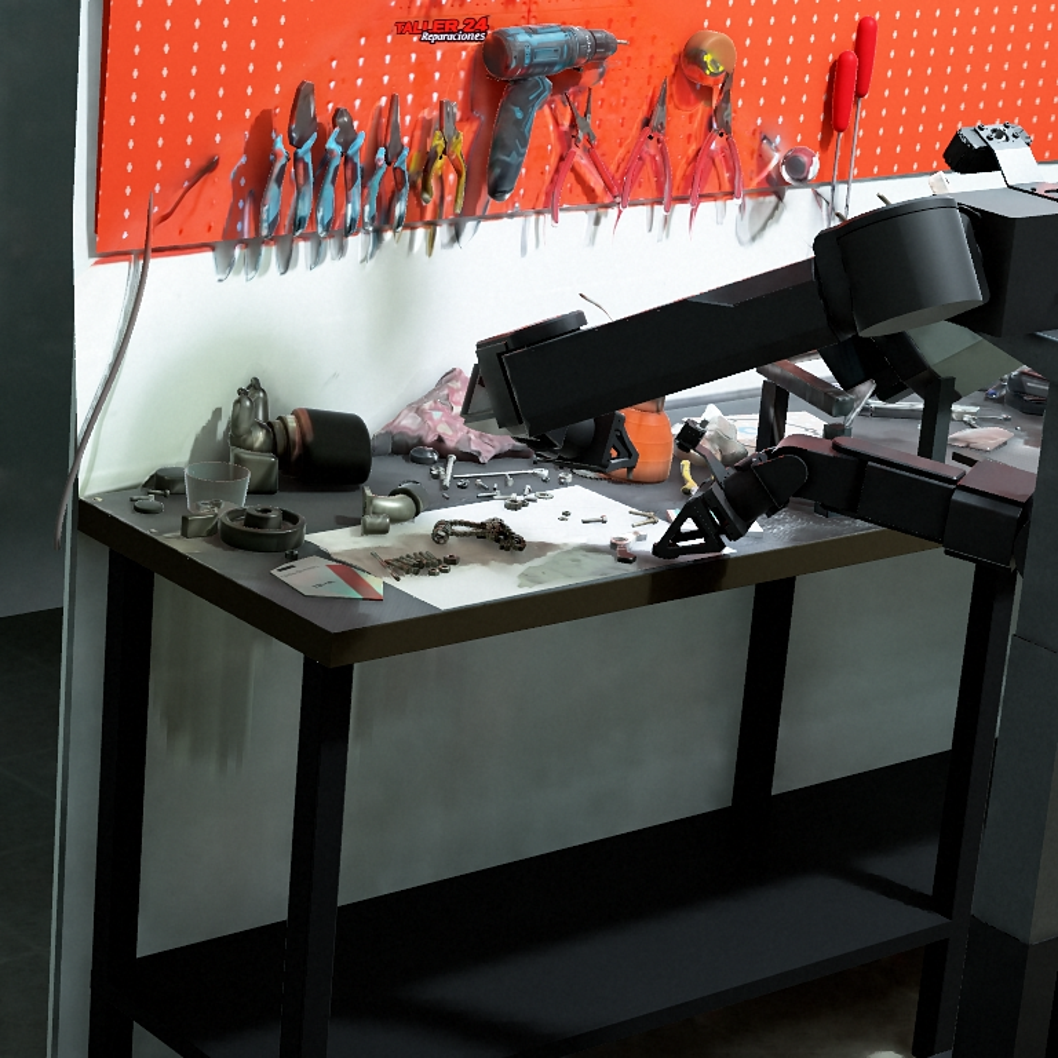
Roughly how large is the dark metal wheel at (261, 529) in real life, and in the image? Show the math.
Physical size: about 9.5 cm
Opposite edges: (219, 529), (305, 529)
Size in the image = 305 - 219 = 86 px
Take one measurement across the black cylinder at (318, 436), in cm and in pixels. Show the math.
Physical size: about 16.5 cm
Opposite edges: (228, 436), (370, 436)
Size in the image = 370 - 228 = 142 px
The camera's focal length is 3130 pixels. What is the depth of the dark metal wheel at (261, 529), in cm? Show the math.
Distance from the camera = focal length * physical size / size in the image = 3130 * 9.5 / 86 = 345.8 cm
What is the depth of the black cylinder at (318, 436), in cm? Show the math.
Distance from the camera = focal length * physical size / size in the image = 3130 * 16.5 / 142 = 363.7 cm
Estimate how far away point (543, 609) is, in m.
3.403
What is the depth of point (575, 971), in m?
3.869
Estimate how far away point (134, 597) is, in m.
3.598
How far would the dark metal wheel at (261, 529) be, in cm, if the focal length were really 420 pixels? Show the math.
Distance from the camera = focal length * physical size / size in the image = 420 * 9.5 / 86 = 46.4 cm
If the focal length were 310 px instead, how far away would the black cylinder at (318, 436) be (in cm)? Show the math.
Distance from the camera = focal length * physical size / size in the image = 310 * 16.5 / 142 = 36.0 cm
